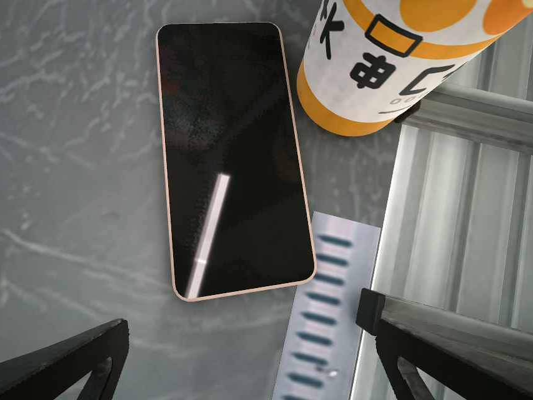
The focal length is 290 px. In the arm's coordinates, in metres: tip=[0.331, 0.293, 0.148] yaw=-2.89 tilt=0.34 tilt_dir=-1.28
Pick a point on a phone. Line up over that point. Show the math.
Phone: pixel (227, 196)
Spot straight below the gripper: (248, 304)
Gap right in the image ≈ -0.012 m
Gap up in the image ≈ 0.059 m
Image right, in the arm's axes = (cos(yaw), sin(yaw)) = (cos(-2.89), sin(-2.89)) = (-0.969, -0.249)
Image up, in the arm's axes = (-sin(yaw), cos(yaw)) = (0.249, -0.969)
Move = gap right × image right + gap up × image up = -0.012 × (-0.969, -0.249) + 0.059 × (0.249, -0.969) = (0.026, -0.054) m
New position = tip + move = (0.331, 0.293) + (0.026, -0.054) = (0.357, 0.239) m
Distance to move = √(0.026² + (-0.054)²) = 0.060 m
Lined up before the move (within 0.02 m)? 0.060 ≥ 0.02, so no
